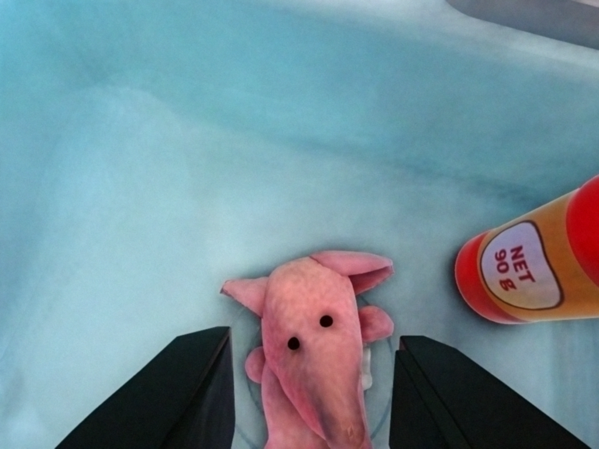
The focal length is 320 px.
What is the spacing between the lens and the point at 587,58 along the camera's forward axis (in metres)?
0.090

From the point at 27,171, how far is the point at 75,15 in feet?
0.163

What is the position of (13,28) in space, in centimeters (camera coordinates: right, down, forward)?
(-7.8, -5.3, 8.8)

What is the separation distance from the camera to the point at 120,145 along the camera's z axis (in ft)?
0.406

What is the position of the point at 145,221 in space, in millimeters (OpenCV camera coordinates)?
(-57, -1, 119)

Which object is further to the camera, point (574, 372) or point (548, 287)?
point (574, 372)

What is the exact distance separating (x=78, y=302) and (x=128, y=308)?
17mm

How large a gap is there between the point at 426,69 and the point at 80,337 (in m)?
0.139

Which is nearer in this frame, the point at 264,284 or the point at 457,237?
the point at 264,284

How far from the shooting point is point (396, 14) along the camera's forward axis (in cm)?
9.0

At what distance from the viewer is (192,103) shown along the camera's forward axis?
0.126 m

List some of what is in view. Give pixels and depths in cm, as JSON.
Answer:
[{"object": "pink toy", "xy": [307, 407], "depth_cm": 7.2}]

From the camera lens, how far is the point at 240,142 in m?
0.130

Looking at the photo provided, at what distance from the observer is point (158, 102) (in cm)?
12.7

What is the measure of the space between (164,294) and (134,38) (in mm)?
87

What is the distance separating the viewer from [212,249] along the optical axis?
118 millimetres

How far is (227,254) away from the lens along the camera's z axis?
118 millimetres
